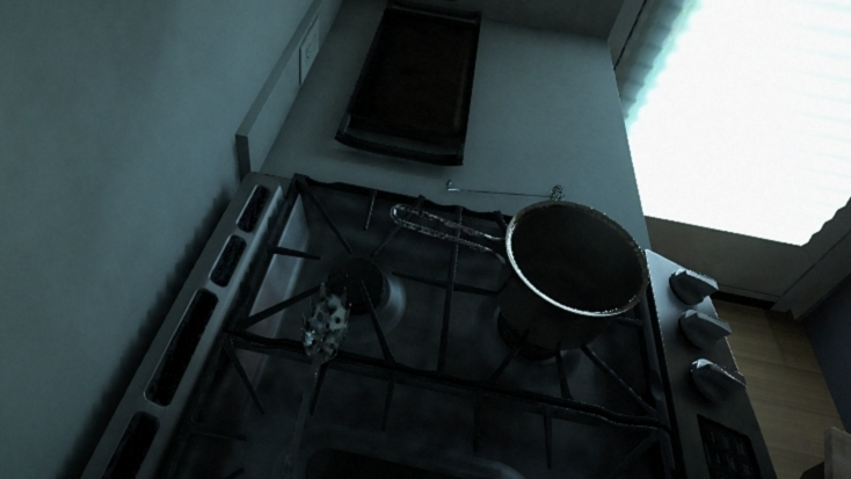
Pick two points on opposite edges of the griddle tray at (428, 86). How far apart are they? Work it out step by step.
Real span ≈ 21.8 cm
Opposite edges: (360, 70), (471, 90)
Span in the image = √((471 - 360)² + (90 - 70)²) = 113 px
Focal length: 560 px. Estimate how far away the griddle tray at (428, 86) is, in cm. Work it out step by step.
Depth = focal length × real span / span in the image = 560 × 21.8 / 113 = 108.0 cm
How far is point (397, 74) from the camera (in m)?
1.088
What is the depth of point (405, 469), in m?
0.598
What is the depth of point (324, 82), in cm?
108.4
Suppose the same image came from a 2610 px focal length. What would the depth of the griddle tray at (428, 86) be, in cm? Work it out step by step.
Depth = focal length × real span / span in the image = 2610 × 21.8 / 113 = 503.5 cm
